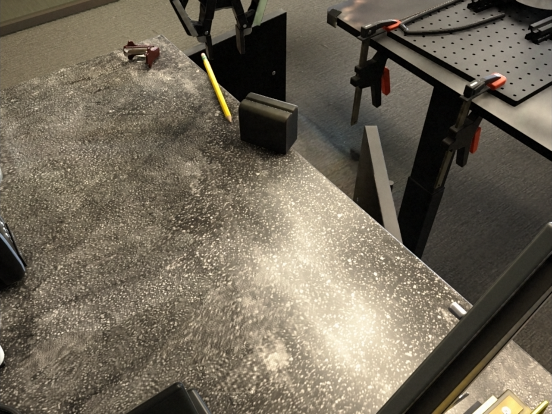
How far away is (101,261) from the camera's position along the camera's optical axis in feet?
1.88

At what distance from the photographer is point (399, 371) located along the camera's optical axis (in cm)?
48.3

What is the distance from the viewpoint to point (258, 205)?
2.058 feet

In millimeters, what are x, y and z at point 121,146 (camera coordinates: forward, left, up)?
(702, 212, 83)

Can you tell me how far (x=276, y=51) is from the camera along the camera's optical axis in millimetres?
1083

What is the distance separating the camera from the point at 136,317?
52.4 centimetres

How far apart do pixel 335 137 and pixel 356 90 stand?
922 mm

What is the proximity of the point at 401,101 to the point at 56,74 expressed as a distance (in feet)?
5.36

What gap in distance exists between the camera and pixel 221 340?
0.51 meters

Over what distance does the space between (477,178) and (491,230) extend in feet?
0.80

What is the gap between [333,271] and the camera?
0.56 meters

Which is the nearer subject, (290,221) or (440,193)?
(290,221)

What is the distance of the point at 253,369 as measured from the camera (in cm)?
48.5

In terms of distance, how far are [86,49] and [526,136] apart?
7.234 ft

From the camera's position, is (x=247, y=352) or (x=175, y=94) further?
(x=175, y=94)

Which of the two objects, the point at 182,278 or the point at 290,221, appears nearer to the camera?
the point at 182,278

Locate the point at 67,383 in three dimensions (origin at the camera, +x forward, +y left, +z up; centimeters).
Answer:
(47.7, 19.4, -16.4)
